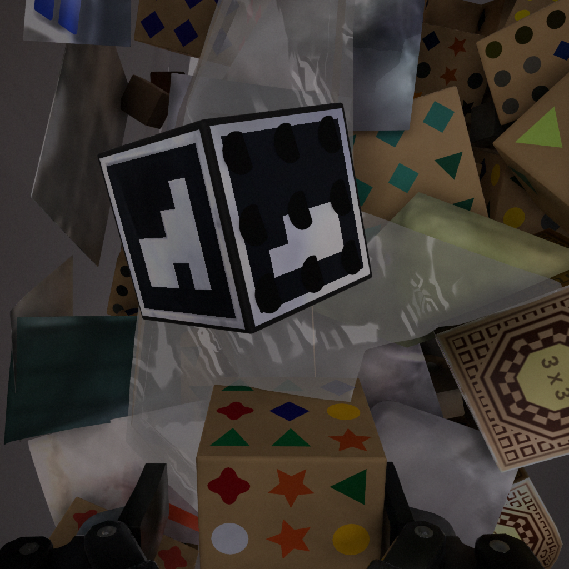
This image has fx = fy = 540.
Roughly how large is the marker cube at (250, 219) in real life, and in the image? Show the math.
True span ≈ 7.7 cm
Edge pixels: (125, 255), (357, 190)
Span in pixels = sqrt((357 - 125)^2 + (255 - 190)^2) = 241 px
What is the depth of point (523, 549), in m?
0.141
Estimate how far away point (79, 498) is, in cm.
22.3
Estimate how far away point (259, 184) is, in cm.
14.5
